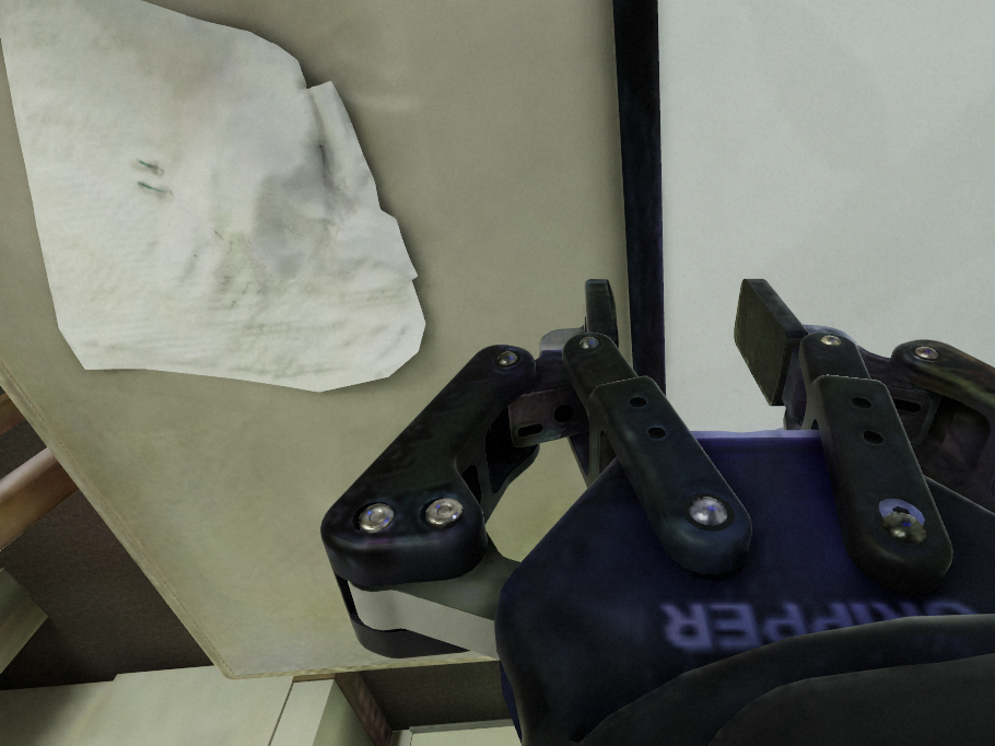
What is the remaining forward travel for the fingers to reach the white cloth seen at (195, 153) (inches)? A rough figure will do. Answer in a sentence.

The white cloth seen at (195, 153) is 5 in ahead.

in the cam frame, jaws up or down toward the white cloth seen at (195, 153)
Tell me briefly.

Needs to go up.

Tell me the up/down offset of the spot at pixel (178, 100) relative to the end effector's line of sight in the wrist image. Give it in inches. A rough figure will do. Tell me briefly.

2 in up.

